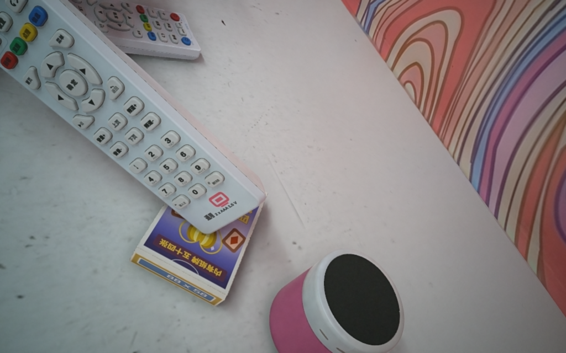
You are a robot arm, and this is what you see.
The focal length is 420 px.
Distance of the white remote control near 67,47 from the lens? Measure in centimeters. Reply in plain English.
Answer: The white remote control near 67,47 has a depth from the camera of 18.6 centimeters.
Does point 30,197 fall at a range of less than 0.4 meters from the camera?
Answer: yes
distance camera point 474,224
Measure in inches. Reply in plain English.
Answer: Point 474,224 sits 18.0 inches from the camera.
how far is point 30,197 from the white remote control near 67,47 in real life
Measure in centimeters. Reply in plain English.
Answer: Measured point to point, the white remote control near 67,47 and point 30,197 are 9.5 centimeters apart.
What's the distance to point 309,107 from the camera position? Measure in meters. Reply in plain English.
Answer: Along the camera's viewing axis, point 309,107 is 0.426 meters out.
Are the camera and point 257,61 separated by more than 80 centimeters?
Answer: no
